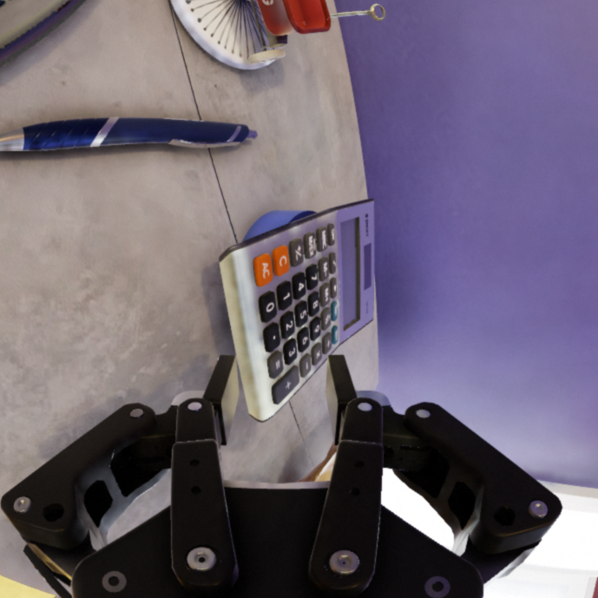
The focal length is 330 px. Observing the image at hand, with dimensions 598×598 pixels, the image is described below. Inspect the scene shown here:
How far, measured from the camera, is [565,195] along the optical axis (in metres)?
0.26

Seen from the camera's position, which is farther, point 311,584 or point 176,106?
point 176,106

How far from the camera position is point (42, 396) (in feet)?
0.32

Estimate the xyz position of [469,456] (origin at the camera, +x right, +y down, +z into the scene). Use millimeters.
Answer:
(46, 42, 72)

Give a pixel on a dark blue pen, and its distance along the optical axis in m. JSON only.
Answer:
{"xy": [239, 133], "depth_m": 0.156}

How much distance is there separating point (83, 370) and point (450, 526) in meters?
0.14

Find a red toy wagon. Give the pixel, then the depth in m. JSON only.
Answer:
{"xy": [303, 0], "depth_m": 0.135}

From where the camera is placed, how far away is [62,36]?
0.07 metres

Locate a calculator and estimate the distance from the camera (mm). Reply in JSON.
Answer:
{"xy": [278, 318], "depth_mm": 166}

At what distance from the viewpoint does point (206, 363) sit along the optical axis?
17.9 cm

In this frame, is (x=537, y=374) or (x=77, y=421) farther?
(x=537, y=374)

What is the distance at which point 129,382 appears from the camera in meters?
0.14

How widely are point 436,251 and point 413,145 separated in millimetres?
138

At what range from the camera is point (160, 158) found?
0.425 ft

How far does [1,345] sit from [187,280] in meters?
0.10

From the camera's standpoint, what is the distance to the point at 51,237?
0.09 metres

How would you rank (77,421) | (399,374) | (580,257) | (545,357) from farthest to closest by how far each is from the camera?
(399,374), (545,357), (580,257), (77,421)

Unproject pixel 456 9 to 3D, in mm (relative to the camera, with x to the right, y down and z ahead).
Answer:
(155, -277, 201)

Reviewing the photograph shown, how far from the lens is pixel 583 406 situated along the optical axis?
39.2 cm

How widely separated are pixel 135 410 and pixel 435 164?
362 millimetres
